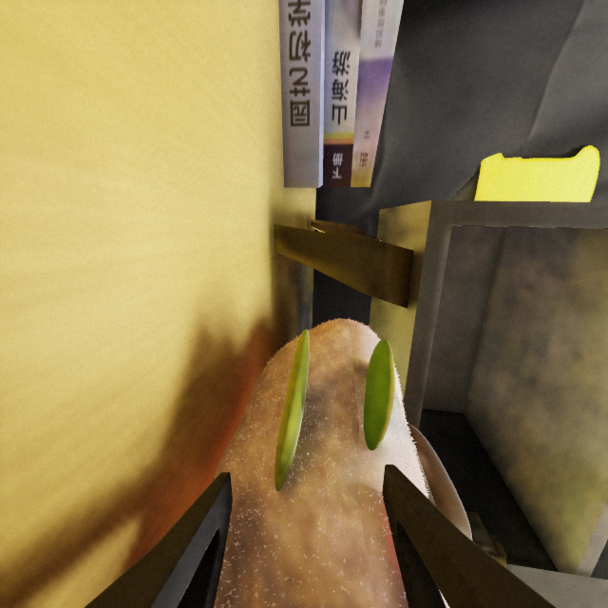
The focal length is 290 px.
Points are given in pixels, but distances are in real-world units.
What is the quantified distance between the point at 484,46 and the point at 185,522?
2.919ft

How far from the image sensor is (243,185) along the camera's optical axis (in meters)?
0.163

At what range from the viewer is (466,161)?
698 millimetres

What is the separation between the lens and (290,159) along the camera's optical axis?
0.847 ft

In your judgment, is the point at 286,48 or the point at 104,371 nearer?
the point at 104,371

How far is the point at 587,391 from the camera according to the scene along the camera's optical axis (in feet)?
0.942

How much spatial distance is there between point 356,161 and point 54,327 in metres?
0.381

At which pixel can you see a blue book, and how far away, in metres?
(295, 62), 0.228 metres

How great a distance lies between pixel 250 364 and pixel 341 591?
5.20 inches

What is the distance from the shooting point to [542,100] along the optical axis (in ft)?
2.118

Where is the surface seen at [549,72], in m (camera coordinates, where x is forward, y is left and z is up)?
(0.624, -0.535, 0.504)

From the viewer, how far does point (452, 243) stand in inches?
18.56

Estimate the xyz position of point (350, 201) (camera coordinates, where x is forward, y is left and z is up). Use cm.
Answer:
(74.8, -12.0, 26.7)

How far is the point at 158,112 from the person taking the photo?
8.7 centimetres

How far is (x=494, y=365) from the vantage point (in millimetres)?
458

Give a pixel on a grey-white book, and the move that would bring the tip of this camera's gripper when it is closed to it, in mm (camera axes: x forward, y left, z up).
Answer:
(340,47), offset (146, -30, 280)

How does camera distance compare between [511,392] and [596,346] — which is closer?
[596,346]

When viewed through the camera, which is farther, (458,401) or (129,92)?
(458,401)

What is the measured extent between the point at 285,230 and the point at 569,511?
1.342 feet
